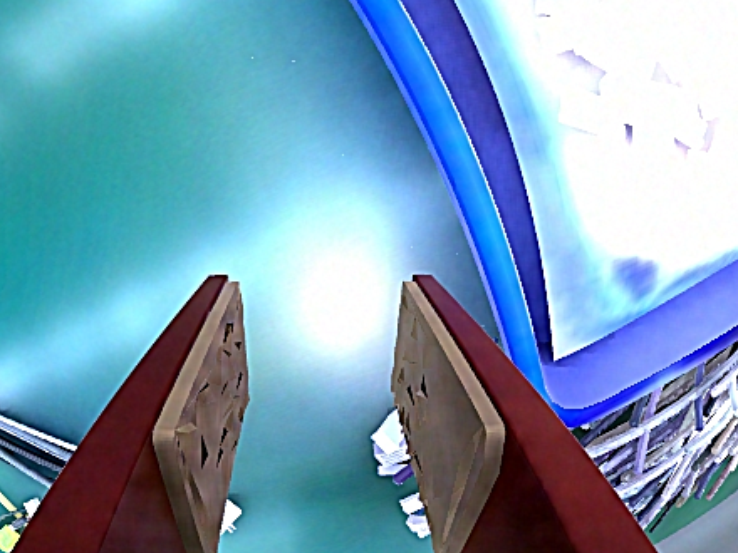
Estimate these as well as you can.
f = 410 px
L/R offset from the jaws to point <633, 263>	112 mm to the right
gripper-frame vertical shift to point <61, 84>	62 mm up
point <61, 84> horizontal offset from tool tip	88 mm to the left
